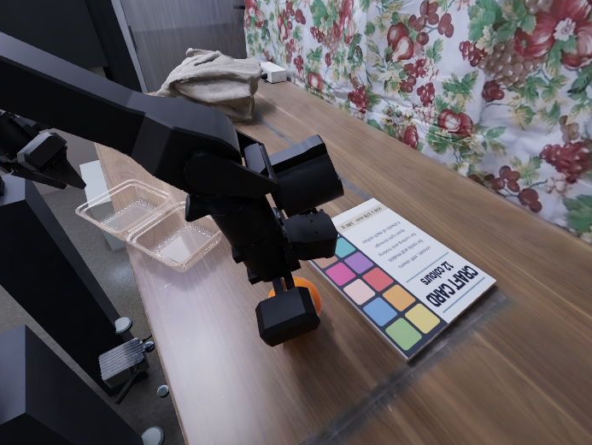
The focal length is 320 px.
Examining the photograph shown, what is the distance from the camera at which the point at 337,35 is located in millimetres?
990

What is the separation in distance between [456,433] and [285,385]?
20.5 cm

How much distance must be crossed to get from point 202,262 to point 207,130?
361 millimetres

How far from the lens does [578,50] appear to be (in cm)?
50.8

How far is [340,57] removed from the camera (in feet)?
3.241

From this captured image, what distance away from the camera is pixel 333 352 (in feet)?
1.432

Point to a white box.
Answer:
(274, 74)

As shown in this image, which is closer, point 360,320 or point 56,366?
point 360,320

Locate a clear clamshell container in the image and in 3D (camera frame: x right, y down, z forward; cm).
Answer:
(116, 212), at (-36.7, -2.0, 66.7)

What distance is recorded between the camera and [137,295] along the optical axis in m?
1.577

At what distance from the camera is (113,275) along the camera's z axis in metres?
1.673

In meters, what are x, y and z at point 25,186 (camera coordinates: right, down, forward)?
(-0.620, -0.083, 0.753)

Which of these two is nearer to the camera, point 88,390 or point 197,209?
point 197,209

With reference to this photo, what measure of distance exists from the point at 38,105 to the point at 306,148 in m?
0.194

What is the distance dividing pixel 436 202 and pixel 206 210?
55.1 centimetres

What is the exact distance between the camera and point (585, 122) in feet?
1.724

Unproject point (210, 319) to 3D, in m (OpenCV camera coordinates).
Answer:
(-0.126, 0.144, 0.478)

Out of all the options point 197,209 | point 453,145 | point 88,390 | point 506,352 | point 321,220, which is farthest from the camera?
point 453,145

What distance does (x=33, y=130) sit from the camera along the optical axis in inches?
20.99
